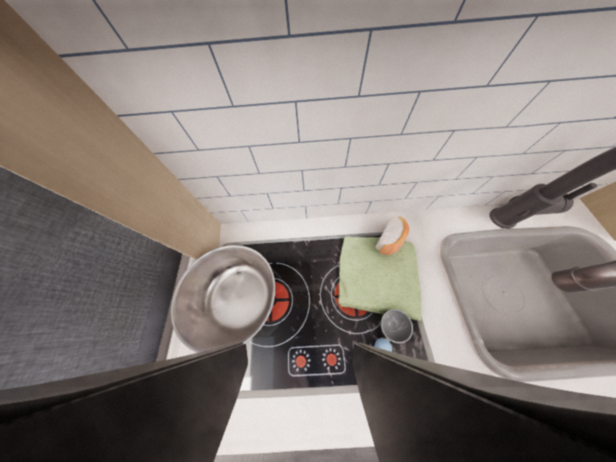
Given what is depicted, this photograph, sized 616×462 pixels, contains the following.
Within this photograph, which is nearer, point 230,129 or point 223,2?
point 223,2

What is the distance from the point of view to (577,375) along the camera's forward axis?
0.675 feet

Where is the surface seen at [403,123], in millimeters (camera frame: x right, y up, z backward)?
(87, 97, -169)

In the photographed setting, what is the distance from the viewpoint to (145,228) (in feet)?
0.552

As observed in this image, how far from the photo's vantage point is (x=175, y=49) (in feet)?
0.377

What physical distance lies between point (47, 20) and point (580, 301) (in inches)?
24.83

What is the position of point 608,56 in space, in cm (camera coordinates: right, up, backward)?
(21.2, 12.3, -13.1)

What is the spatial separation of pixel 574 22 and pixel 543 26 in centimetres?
1.8

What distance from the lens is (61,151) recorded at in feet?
0.374

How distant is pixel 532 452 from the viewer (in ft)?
0.060

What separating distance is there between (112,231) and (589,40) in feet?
1.615

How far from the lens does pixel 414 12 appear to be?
0.107 metres

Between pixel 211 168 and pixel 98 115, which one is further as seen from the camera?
pixel 211 168

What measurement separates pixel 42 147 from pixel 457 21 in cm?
25.3

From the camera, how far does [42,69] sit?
0.107 metres

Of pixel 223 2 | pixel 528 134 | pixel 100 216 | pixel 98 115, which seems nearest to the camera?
pixel 223 2

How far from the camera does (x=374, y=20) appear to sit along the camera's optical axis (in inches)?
4.27
